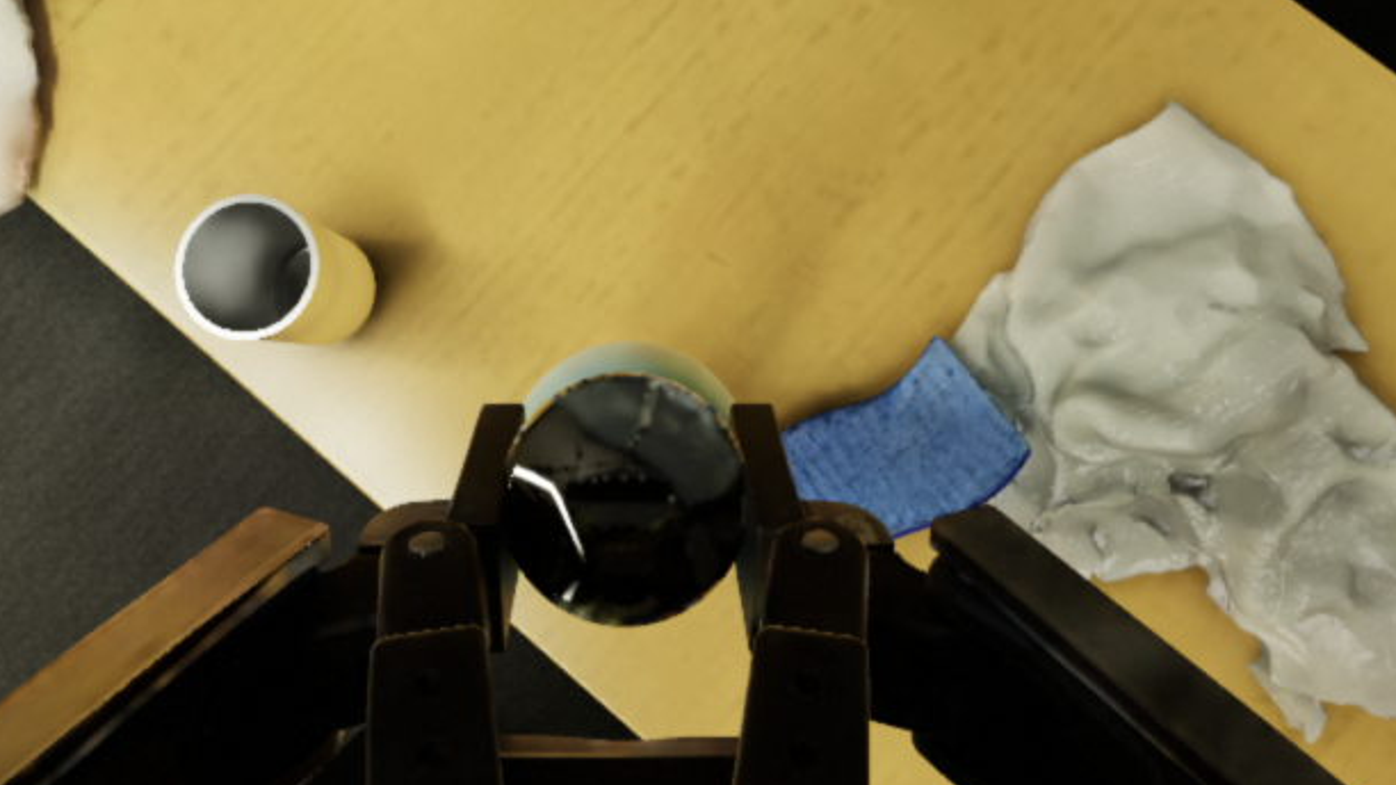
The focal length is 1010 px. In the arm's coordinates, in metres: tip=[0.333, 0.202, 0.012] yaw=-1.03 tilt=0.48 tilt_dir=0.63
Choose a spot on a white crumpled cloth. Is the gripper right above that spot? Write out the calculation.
White crumpled cloth: pixel (1200, 434)
Where the gripper would land: (630, 450)
Error right in the picture ≈ 0.207 m
Error up in the picture ≈ -0.003 m
Picture right, in the arm's axes = (cos(yaw), sin(yaw)) = (cos(-1.03), sin(-1.03)) = (0.515, -0.857)
Picture up, in the arm's axes = (-sin(yaw), cos(yaw)) = (0.857, 0.515)
Move = error right · picture right + error up · picture up = 0.207 · (0.515, -0.857) + (-0.003) · (0.857, 0.515) = (0.104, -0.179) m
Target = tip + move = (0.333, 0.202) + (0.104, -0.179) = (0.437, 0.023) m
Length of the move = √(0.104² + (-0.179)²) = 0.207 m
Lined up (within 0.02 m)? 0.207 ≥ 0.02, so no
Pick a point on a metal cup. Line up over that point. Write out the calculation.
Metal cup: pixel (261, 263)
Where the gripper would land: (630, 450)
Error right in the picture ≈ -0.186 m
Error up in the picture ≈ 0.073 m
Picture right, in the arm's axes = (cos(yaw), sin(yaw)) = (cos(-1.03), sin(-1.03)) = (0.515, -0.857)
Picture up, in the arm's axes = (-sin(yaw), cos(yaw)) = (0.857, 0.515)
Move = error right · picture right + error up · picture up = -0.186 · (0.515, -0.857) + 0.073 · (0.857, 0.515) = (-0.033, 0.197) m
Target = tip + move = (0.333, 0.202) + (-0.033, 0.197) = (0.300, 0.399) m
Length of the move = √((-0.033)² + 0.197²) = 0.200 m
Lined up before the move (within 0.02 m)? 0.200 ≥ 0.02, so no
